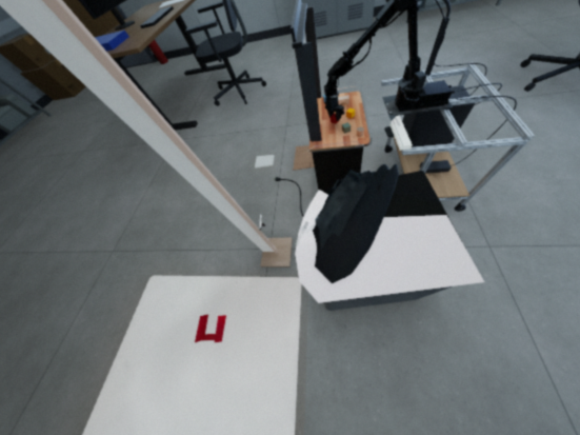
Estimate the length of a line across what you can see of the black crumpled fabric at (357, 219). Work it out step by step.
Physical size: about 20.2 cm
Edges: (324, 203), (377, 230)
Size in the image = sqrt((377 - 324)^2 + (230 - 203)^2) = 59 px
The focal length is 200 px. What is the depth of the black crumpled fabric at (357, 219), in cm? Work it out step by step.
Depth = focal length * physical size / size in the image = 200 * 20.2 / 59 = 68.5 cm
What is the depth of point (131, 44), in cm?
153.2
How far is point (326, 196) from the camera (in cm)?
76.5
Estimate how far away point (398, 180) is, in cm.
75.0
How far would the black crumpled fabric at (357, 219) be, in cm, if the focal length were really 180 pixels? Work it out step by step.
Depth = focal length * physical size / size in the image = 180 * 20.2 / 59 = 61.6 cm
